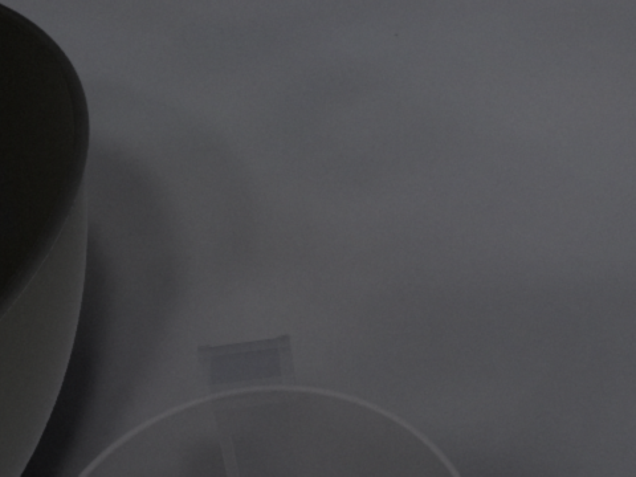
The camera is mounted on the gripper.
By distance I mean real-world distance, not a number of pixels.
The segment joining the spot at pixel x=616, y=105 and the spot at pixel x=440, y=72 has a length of 7.1 cm.
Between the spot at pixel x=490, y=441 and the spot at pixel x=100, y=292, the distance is 13.0 cm.
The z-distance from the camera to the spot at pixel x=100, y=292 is 31.1 cm.
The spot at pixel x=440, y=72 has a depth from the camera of 39.6 cm.
